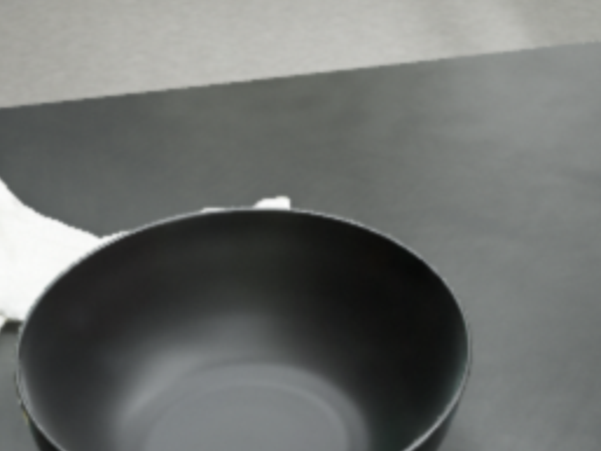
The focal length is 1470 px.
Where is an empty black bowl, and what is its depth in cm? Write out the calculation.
Pixel: (143, 375)
Opposite edges: (40, 450), (464, 309)
Apparent size = sqrt((464 - 40)**2 + (450 - 309)**2) = 447 px
Physical size ~ 17.2 cm
Distance from the camera = focal length * physical size / apparent size = 1470 * 17.2 / 447 = 56.6 cm
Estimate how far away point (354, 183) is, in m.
0.757
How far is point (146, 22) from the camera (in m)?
2.505
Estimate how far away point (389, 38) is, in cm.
246.5
